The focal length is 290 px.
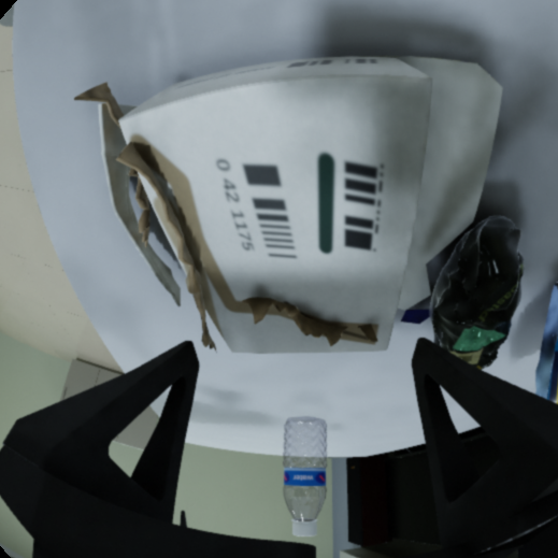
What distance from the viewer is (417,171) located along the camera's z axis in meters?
0.049

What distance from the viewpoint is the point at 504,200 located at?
8.2 centimetres

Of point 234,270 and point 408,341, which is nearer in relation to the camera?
point 234,270

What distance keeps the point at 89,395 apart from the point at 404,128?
0.095m

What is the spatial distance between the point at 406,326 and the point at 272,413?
25.8 cm

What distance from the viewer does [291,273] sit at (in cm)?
7.7

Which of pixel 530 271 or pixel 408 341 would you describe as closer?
pixel 530 271

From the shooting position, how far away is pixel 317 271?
7.6 cm

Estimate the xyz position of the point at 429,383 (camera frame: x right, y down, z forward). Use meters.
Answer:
(0.054, 0.038, 0.089)

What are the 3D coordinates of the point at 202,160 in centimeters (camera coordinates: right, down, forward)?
(-1.6, -2.3, 5.3)

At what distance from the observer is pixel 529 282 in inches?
4.50

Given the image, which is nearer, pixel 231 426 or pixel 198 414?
pixel 198 414

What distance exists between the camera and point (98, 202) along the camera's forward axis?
4.04 inches

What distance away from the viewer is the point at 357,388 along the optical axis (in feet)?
0.817

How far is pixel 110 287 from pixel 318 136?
0.152 meters

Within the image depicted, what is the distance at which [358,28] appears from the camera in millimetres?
51

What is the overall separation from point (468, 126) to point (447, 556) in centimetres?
12.5

